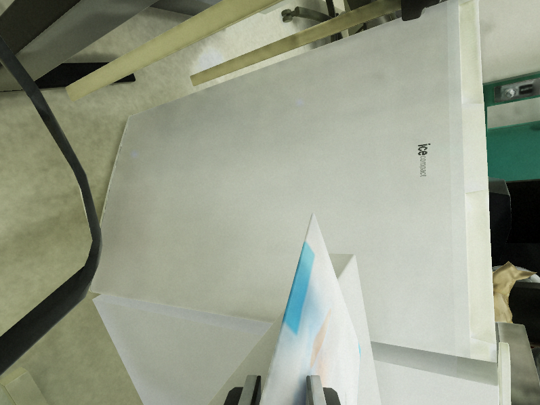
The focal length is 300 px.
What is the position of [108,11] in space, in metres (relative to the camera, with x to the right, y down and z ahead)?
(-0.196, -0.234, 0.396)

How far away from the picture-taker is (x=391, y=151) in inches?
15.76

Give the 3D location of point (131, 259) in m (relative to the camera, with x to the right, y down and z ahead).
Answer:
(-0.297, 0.125, 0.674)

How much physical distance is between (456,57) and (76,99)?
475 millimetres

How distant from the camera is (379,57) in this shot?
45.8 cm

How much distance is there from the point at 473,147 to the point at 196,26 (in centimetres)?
32.0

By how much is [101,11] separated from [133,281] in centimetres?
48.4

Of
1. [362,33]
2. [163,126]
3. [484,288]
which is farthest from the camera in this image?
[163,126]

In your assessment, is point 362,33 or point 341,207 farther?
point 362,33

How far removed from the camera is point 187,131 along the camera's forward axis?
2.241 ft

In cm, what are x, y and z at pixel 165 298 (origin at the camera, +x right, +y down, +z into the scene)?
(-19.7, 18.3, 58.7)

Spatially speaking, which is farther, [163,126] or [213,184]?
[163,126]

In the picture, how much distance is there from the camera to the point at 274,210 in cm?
48.7

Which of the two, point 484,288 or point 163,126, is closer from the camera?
point 484,288

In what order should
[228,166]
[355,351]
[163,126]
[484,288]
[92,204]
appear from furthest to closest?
[163,126], [228,166], [484,288], [355,351], [92,204]

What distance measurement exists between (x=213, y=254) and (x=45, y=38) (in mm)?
382

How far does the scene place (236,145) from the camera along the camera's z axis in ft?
1.894

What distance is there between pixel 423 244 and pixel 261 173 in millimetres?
279

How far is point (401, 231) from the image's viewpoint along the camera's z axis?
367 millimetres

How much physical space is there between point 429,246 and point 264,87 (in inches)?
16.10

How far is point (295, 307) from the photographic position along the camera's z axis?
145mm

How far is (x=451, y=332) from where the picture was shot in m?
0.313

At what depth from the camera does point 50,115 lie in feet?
0.265
